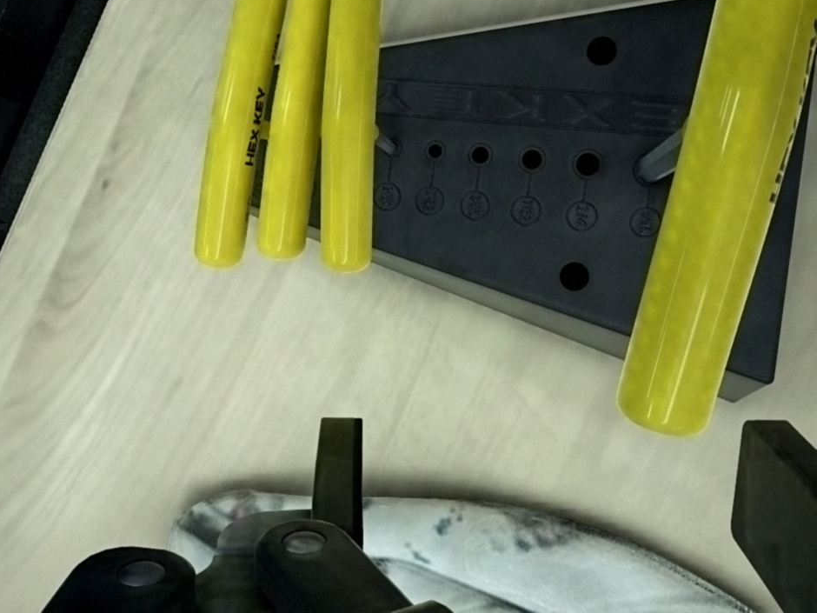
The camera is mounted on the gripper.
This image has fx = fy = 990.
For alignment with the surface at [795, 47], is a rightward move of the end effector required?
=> yes
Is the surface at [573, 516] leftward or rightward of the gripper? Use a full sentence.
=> The surface at [573, 516] is positioned to the gripper's right.
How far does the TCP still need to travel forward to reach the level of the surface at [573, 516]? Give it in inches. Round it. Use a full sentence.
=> Only counting the approach direction, the surface at [573, 516] is forward of the fingertip plane by 7 in.
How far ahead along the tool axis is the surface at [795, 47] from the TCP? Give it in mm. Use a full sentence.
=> In the pointing direction, the distance still to close between the jaws and the surface at [795, 47] is 28 mm.
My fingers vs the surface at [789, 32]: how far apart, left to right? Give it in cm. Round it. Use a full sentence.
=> The sideways correction needed to align the end effector with the surface at [789, 32] is 5 cm right.
